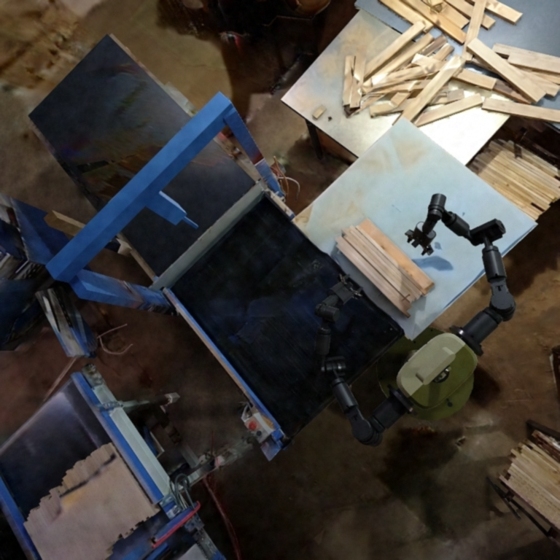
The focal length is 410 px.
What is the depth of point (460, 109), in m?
2.46
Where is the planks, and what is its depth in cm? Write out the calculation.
Location: (135, 491)
Opposite edges: (62, 485), (116, 541)
Span in pixels = sqrt((116 - 62)^2 + (541 - 485)^2) = 78 px
True span ≈ 45.8 cm
Depth = focal length * true span / span in pixels = 410 * 45.8 / 78 = 240.7 cm
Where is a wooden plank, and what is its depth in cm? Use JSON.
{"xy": [467, 74], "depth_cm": 244.9}
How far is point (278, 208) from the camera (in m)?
2.41
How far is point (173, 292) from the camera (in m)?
2.48
